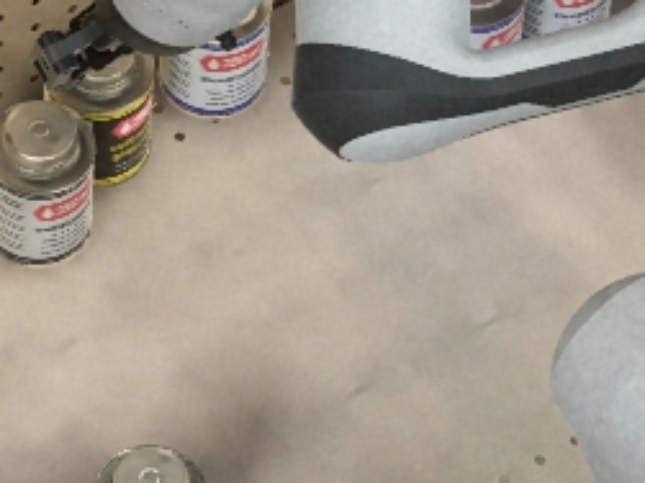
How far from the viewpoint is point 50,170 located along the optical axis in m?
3.777

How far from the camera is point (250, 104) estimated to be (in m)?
3.911

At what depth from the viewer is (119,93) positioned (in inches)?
150.29

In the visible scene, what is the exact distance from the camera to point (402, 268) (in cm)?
385.3

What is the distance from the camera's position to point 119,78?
380.5cm

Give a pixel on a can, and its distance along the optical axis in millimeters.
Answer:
[32,224], 3803 millimeters

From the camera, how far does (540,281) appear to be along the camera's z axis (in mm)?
3853

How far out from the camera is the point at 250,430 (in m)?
3.784
